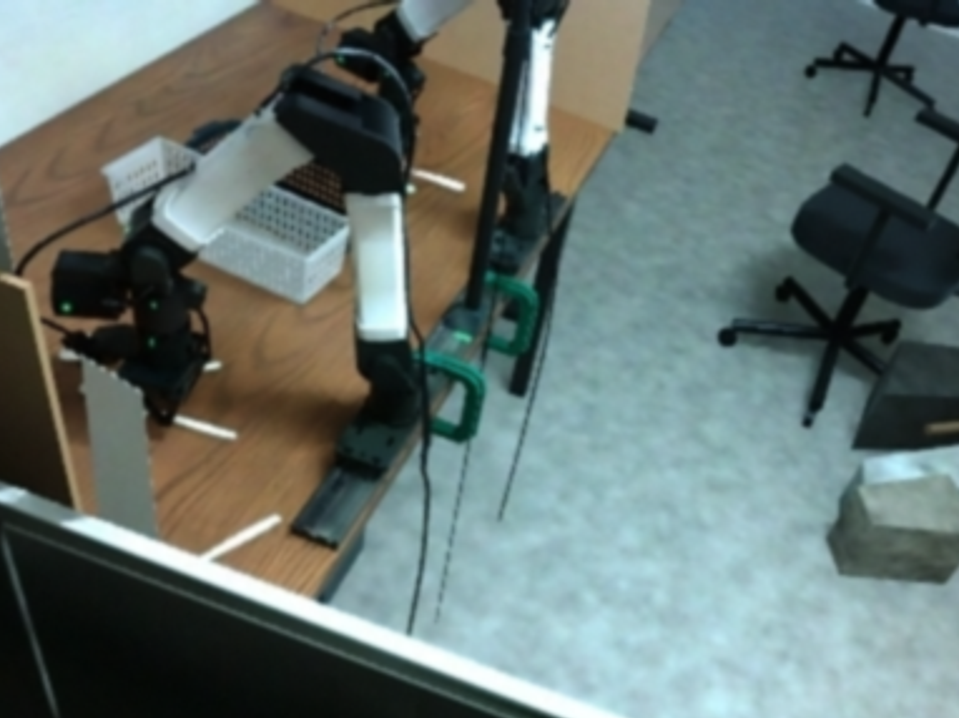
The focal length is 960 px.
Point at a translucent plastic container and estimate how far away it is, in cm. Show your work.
Pixel: (229, 252)
Edge pixels: (258, 285), (298, 196)
Apparent size = sqrt((298 - 258)^2 + (285 - 196)^2) = 98 px
Physical size: about 14.8 cm
Distance = focal length * physical size / apparent size = 960 * 14.8 / 98 = 145.0 cm
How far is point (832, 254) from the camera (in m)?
2.465
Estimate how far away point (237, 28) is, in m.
1.940
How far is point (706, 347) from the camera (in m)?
2.840
